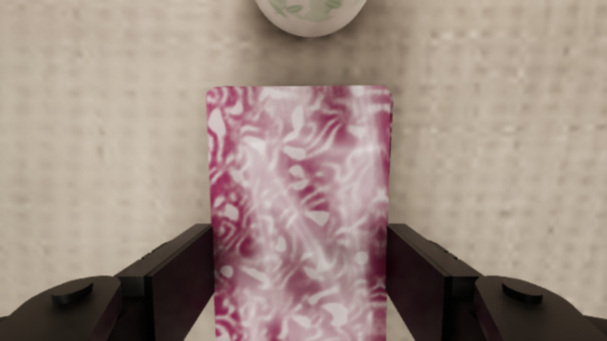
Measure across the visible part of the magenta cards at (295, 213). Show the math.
Real size: about 5.7 cm
Opposite edges: (210, 213), (387, 213)
Apparent size = 387 - 210 = 177 px
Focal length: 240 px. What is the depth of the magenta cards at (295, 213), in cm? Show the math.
Distance from the camera = focal length * real size / apparent size = 240 * 5.7 / 177 = 7.7 cm
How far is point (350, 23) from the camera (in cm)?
9.8
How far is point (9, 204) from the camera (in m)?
0.106
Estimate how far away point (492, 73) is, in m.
0.101
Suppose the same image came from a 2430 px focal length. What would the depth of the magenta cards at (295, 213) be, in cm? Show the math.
Distance from the camera = focal length * real size / apparent size = 2430 * 5.7 / 177 = 78.3 cm
